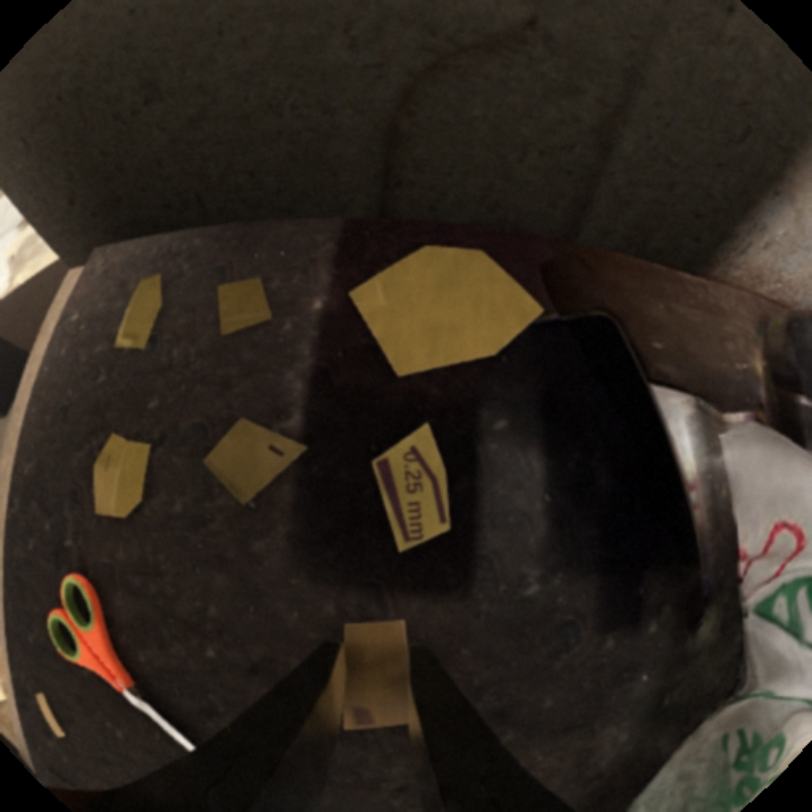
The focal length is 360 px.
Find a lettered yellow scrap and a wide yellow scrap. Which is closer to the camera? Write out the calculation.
Lettered yellow scrap: pixel (413, 476), depth ≈ 12.6 cm
Wide yellow scrap: pixel (435, 283), depth ≈ 15.4 cm
Comparison: 12.6 < 15.4
Closer: lettered yellow scrap
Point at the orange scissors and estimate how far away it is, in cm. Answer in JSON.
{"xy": [110, 666], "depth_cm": 8.7}
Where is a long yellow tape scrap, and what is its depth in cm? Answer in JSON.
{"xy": [141, 297], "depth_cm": 15.3}
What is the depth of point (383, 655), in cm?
6.9
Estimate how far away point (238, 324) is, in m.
0.147
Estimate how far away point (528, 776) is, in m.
0.027
